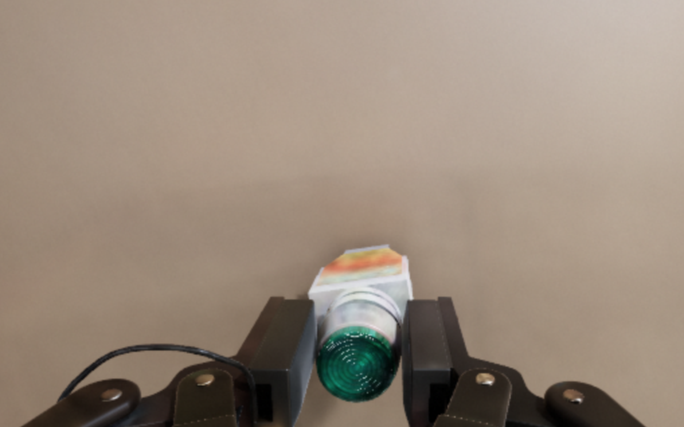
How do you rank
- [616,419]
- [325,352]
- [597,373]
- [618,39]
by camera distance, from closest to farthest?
[616,419] < [325,352] < [618,39] < [597,373]

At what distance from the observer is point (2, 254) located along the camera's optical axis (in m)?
0.247

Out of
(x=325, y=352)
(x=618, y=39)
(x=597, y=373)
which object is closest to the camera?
(x=325, y=352)

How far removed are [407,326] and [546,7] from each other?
0.143m

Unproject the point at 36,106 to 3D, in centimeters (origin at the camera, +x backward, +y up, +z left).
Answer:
(-23.0, 4.5, 12.7)

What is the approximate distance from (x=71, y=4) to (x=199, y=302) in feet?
0.443

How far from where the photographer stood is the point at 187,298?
244 millimetres

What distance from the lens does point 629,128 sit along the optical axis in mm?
208

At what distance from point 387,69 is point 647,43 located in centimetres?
10.8

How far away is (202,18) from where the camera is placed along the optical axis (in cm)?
21.5

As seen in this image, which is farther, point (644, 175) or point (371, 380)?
point (644, 175)

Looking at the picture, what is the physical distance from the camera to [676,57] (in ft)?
0.655

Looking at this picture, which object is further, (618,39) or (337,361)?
(618,39)

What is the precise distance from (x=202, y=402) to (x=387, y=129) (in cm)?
14.1

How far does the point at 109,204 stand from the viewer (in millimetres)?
237

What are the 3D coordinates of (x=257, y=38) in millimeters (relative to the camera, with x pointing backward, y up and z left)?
(-215, 72, 34)

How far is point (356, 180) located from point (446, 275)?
6.0 cm

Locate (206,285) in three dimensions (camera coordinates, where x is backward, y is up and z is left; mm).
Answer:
(-241, -33, 62)

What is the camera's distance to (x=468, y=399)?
0.345 ft

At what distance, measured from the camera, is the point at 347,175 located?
0.224m

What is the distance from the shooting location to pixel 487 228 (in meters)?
0.223

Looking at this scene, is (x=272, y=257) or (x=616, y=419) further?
(x=272, y=257)

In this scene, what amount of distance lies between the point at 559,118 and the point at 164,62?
168 millimetres
